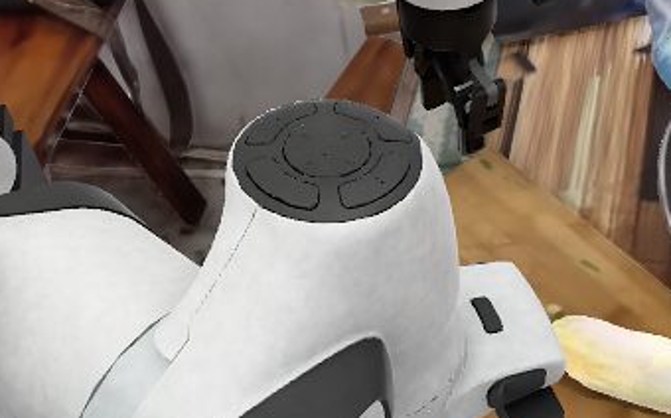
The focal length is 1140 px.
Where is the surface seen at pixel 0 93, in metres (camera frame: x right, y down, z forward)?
(-0.450, -0.155, 1.571)

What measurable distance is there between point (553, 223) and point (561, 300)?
0.080m

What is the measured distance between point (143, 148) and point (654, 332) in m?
1.067

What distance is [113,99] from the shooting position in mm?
1716

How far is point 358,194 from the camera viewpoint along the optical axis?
395 millimetres

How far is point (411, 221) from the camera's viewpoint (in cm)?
40.4

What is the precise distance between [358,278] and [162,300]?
2.90 inches

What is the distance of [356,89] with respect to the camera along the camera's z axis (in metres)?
1.515

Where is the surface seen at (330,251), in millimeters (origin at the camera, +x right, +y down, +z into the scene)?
(-2, 15, 391)

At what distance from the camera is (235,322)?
0.394 metres

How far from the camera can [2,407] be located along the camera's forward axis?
0.435 meters

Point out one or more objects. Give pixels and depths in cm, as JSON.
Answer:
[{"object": "bench", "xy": [68, 44], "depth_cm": 161.9}]

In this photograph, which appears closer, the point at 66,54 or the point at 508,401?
the point at 508,401

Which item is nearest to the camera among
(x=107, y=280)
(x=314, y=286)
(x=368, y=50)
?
(x=314, y=286)

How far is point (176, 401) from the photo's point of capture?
390 mm

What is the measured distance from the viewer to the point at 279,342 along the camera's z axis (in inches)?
15.52

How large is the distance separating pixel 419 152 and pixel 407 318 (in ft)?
0.210

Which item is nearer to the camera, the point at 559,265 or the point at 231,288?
the point at 231,288
